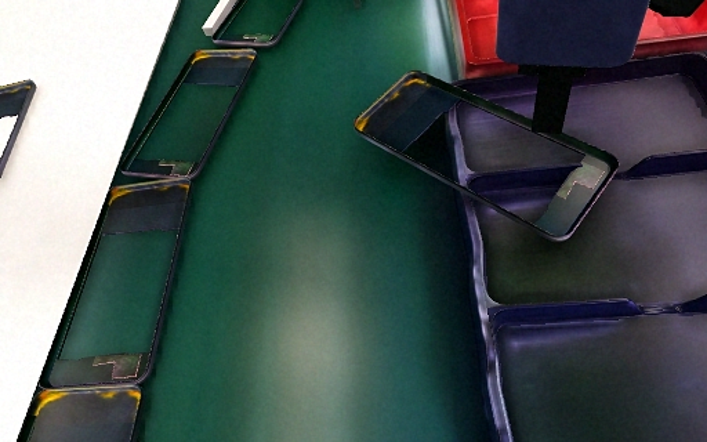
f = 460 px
Determine the additional camera distance of point (666, 438) over point (573, 25).
Answer: 68 mm
What's the depth of point (499, 397) in this frame?
Answer: 226 mm
What is the Euclidean distance between point (666, 438) and point (499, 397)?
Answer: 80 mm
How far away does point (145, 133) sit from the point where this was shot?
Answer: 424 mm
How much distance separates the camera from point (576, 430)?
Answer: 228 mm
